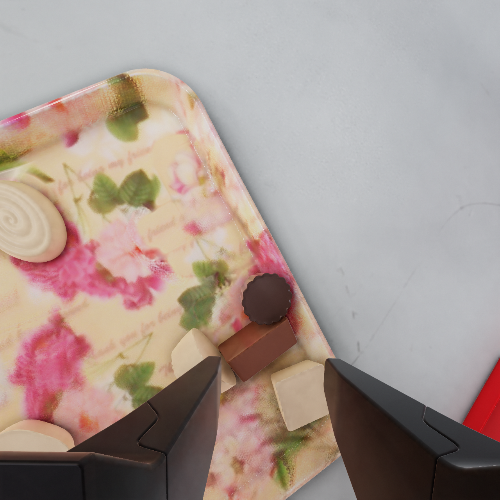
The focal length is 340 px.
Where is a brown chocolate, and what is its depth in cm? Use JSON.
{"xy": [275, 340], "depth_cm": 15.9}
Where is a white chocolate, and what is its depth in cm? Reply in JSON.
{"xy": [297, 412], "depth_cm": 17.0}
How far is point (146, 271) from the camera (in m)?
0.163
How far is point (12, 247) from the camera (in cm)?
13.7
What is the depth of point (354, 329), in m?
0.199
